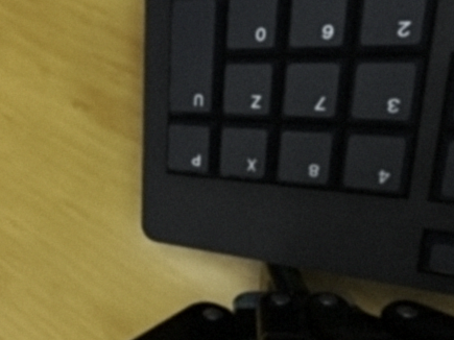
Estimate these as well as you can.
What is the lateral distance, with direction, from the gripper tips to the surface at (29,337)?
left: 4.5 inches
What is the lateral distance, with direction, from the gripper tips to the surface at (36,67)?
left: 3.8 inches
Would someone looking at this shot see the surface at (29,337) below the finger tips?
yes
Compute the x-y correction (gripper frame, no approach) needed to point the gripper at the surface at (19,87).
left: 4.2 inches / up: 2.4 inches
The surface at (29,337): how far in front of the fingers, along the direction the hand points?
2.2 inches
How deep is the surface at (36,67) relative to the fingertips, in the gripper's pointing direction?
2.1 inches
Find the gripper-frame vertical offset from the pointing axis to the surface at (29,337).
down: 2.6 inches
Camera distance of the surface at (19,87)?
8.1 inches
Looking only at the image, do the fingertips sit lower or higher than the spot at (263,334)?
higher
